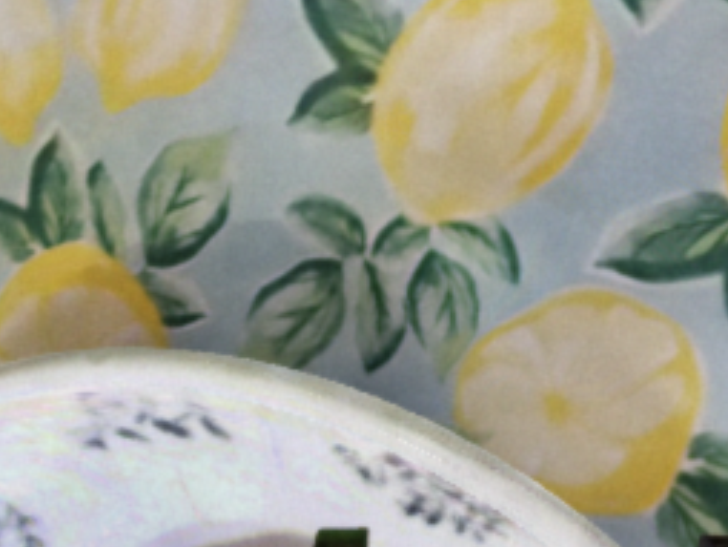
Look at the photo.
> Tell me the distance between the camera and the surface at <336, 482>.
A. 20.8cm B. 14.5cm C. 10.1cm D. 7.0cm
A
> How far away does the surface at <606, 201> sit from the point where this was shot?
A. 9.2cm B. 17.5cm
B
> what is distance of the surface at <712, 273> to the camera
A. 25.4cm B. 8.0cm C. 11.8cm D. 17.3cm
D
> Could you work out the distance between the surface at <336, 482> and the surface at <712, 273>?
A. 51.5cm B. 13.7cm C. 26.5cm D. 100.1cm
B
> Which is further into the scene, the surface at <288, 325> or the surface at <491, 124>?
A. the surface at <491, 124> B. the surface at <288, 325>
B
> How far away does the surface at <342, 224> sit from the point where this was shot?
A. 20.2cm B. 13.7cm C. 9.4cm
A
